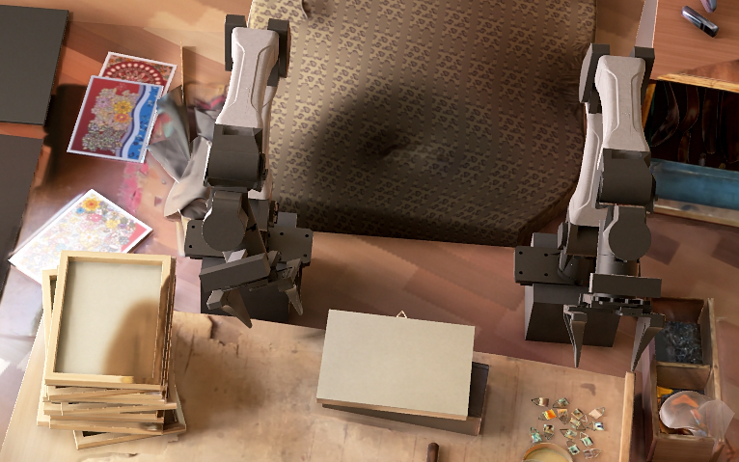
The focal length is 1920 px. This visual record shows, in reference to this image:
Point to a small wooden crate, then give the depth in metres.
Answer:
[688,311], 3.078 metres

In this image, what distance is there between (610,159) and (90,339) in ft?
2.507

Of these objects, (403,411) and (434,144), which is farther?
(434,144)

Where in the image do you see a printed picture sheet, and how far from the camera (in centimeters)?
[116, 131], 330.8 centimeters

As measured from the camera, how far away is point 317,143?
3211 millimetres

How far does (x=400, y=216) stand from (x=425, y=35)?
418mm

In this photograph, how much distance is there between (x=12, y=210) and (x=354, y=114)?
1.954ft

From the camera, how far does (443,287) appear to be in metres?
3.134

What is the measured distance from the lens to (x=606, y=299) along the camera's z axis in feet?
8.411

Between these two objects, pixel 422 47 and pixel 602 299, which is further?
pixel 422 47

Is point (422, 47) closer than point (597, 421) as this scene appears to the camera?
No

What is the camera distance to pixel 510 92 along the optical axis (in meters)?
3.351

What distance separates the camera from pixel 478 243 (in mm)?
3192

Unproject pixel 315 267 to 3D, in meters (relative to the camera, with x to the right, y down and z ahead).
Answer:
(-0.088, 0.060, 3.143)

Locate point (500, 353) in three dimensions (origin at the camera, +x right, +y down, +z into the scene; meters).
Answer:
(0.208, 0.195, 3.058)

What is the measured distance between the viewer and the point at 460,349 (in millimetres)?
2851

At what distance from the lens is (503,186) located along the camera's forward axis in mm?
3212

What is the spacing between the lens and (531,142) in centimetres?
328.2

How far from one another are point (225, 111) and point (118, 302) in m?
0.332
